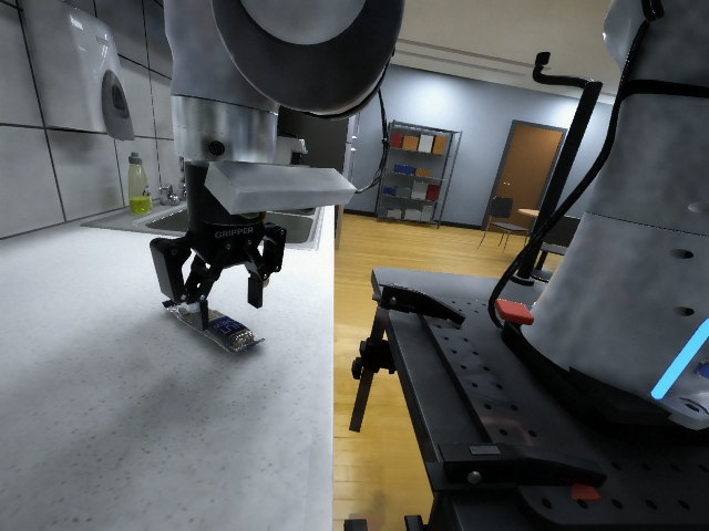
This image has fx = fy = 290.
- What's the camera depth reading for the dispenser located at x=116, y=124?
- 0.648 metres.
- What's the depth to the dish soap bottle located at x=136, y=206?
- 0.780 metres.
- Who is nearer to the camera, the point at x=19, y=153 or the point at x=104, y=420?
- The point at x=104, y=420.
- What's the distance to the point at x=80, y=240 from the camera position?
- 0.589 metres.
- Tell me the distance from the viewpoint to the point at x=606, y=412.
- 0.230 metres.
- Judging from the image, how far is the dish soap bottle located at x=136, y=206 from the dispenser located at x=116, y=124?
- 0.212 metres.
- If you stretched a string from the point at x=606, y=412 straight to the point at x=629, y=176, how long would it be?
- 0.192 metres.
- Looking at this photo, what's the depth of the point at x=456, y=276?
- 0.603 metres.
